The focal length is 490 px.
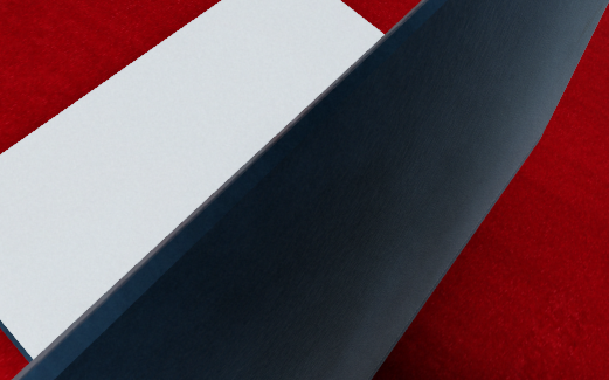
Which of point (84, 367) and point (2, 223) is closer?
point (84, 367)

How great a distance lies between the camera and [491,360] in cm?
21.7

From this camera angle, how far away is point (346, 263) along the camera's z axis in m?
0.07

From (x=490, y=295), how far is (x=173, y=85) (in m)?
0.16

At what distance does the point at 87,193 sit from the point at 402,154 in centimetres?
14.7

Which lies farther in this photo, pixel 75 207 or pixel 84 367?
pixel 75 207

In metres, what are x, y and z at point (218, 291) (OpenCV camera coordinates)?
(-0.008, 0.009, 0.044)

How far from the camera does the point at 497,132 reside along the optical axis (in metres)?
0.13

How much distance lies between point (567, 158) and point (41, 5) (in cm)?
27.5

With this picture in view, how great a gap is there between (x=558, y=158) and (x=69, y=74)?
24.3 cm

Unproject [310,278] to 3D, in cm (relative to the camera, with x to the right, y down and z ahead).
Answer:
(0.0, 1.1, 6.5)

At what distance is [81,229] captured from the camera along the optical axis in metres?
0.17

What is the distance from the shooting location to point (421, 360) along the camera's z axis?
20.9cm

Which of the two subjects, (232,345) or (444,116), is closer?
(232,345)

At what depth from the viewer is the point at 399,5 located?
28.1 cm

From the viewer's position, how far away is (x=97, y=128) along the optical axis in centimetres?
19.0

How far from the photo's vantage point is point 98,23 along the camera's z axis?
8.92 inches

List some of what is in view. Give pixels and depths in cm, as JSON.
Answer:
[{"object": "blue notebook", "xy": [218, 275], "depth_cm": 4.3}]
